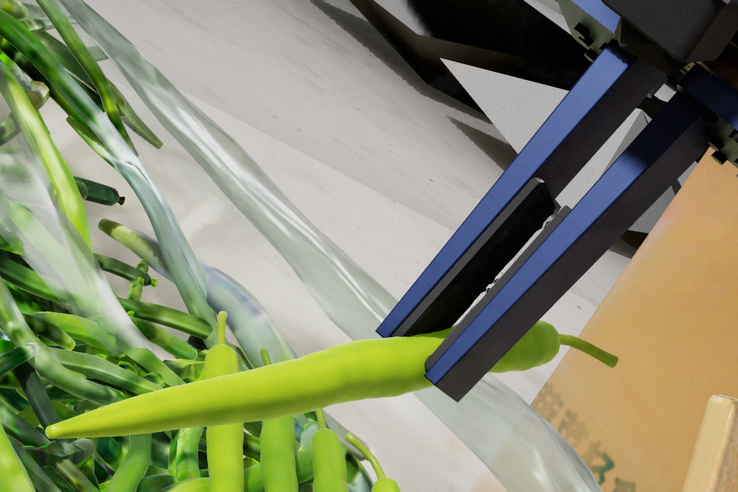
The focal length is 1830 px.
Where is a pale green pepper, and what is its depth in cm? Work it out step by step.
Position in the image: (349, 382)
Endpoints: (250, 369), (259, 420)
Size in pixels = √((259 - 250)² + (420 - 369)²) = 52 px
Physical size ≈ 1.1 cm
Distance = focal length × physical size / size in pixels = 1830 × 1.1 / 52 = 38.7 cm
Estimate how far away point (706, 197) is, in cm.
111.1
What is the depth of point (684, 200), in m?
1.127
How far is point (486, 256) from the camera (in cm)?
43.2
